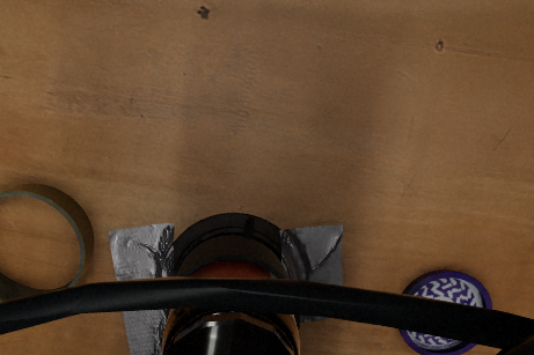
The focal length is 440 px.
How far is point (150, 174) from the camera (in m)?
0.308
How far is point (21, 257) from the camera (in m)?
0.322
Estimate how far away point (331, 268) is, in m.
0.321
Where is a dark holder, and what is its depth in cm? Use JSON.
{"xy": [236, 245], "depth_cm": 27.4}
